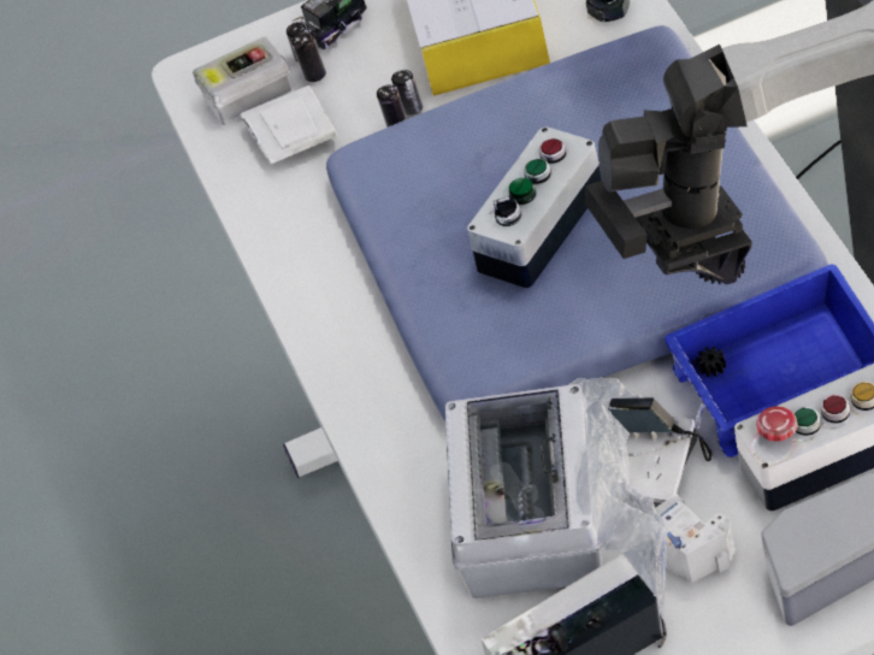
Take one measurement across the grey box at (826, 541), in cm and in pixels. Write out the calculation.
True span: about 10.1 cm
Edge pixels: (808, 499), (849, 593)
Span in pixels = sqrt((849 - 808)^2 + (593 - 499)^2) = 103 px
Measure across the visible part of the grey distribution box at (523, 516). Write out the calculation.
True span: about 20.8 cm
Edge pixels: (514, 392), (529, 590)
Span in pixels = sqrt((529 - 514)^2 + (590 - 392)^2) = 199 px
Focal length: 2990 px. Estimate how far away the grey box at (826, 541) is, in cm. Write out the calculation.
Depth = focal length * true span / span in pixels = 2990 * 10.1 / 103 = 293.2 cm
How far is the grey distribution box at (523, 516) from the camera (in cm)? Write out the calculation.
Depth = focal length * true span / span in pixels = 2990 * 20.8 / 199 = 312.5 cm
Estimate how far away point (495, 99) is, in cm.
347.8
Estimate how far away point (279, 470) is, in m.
4.173
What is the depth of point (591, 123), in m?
3.420
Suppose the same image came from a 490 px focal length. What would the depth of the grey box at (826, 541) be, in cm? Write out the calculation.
Depth = focal length * true span / span in pixels = 490 * 10.1 / 103 = 48.0 cm
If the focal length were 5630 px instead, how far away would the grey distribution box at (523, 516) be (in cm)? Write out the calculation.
Depth = focal length * true span / span in pixels = 5630 * 20.8 / 199 = 588.5 cm
